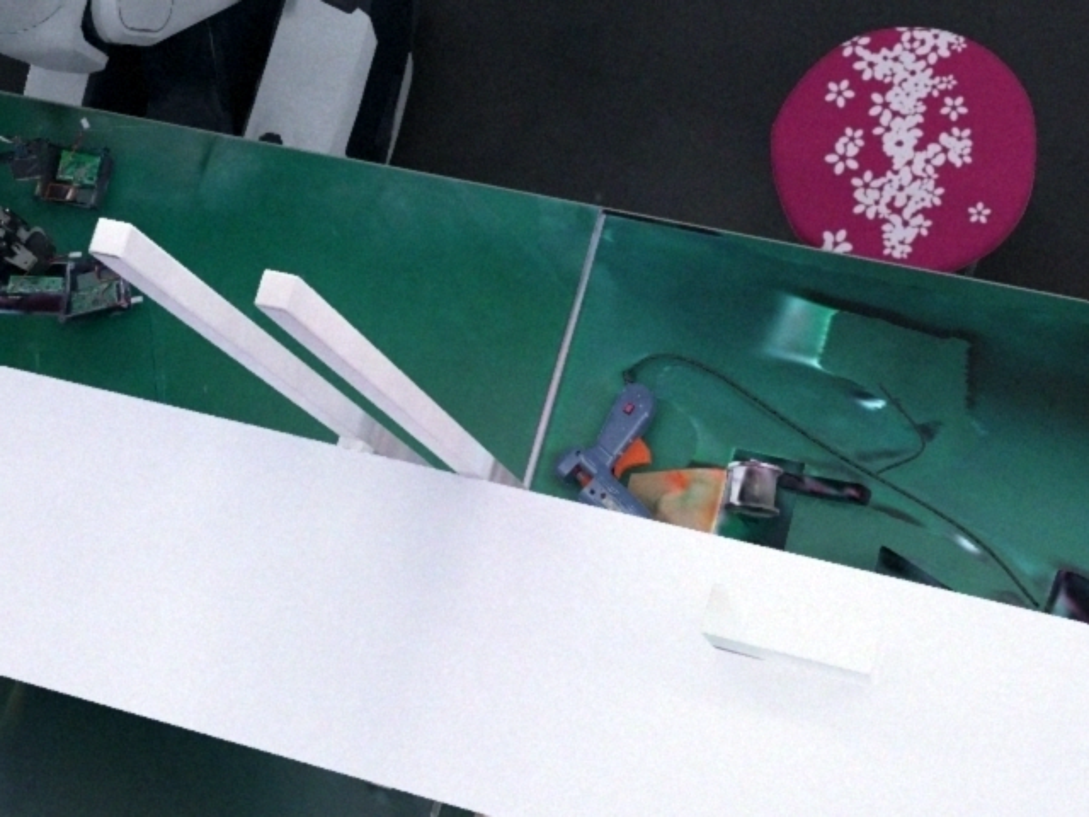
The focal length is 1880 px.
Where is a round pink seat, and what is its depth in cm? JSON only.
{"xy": [846, 162], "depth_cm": 274.5}
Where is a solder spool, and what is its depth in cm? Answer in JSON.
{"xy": [752, 492], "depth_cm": 227.5}
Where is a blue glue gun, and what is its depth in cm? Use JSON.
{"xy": [627, 426], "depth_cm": 235.7}
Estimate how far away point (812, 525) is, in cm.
231.1
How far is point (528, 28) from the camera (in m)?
3.453
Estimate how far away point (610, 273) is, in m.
2.448
